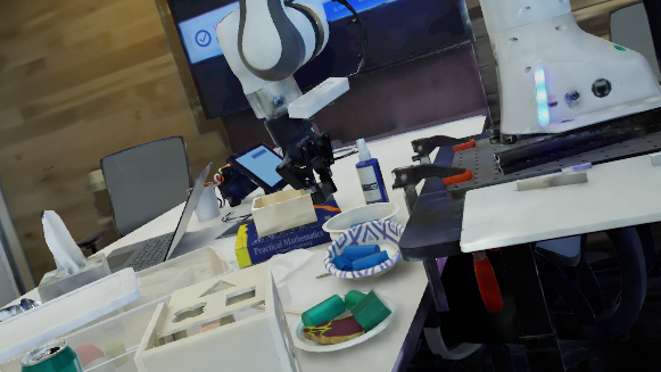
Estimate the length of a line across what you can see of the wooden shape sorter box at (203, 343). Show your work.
Real size ~ 15.6 cm
Edges: (135, 365), (286, 318)
Size in pixels = sqrt((286 - 135)**2 + (365 - 318)**2) = 158 px
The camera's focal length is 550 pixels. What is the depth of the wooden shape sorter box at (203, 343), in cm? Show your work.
Depth = focal length * real size / size in pixels = 550 * 15.6 / 158 = 54.3 cm
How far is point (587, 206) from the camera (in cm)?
51.4
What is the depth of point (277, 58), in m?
0.775
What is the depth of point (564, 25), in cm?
71.1
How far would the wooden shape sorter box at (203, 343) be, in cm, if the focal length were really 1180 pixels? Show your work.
Depth = focal length * real size / size in pixels = 1180 * 15.6 / 158 = 116.5 cm
